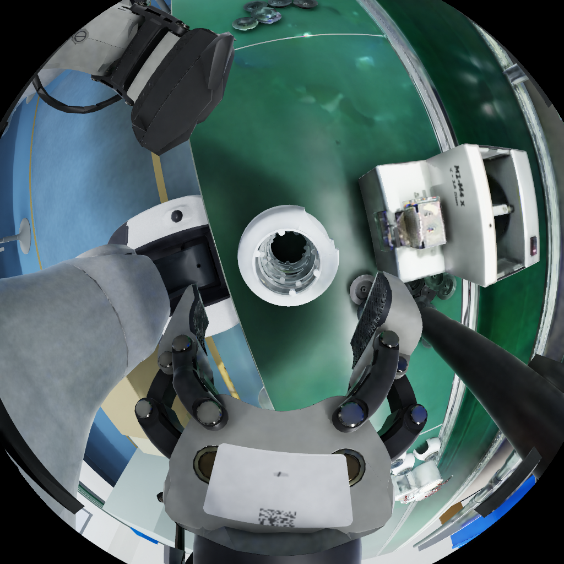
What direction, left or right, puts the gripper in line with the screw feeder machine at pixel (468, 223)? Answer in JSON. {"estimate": "right"}
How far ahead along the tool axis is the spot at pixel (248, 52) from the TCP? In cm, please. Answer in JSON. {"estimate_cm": 28.5}
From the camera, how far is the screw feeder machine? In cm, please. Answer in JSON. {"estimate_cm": 14.0}
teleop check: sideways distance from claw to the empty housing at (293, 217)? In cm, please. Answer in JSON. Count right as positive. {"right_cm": 0.6}
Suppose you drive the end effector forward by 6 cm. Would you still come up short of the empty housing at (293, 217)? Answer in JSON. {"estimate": false}
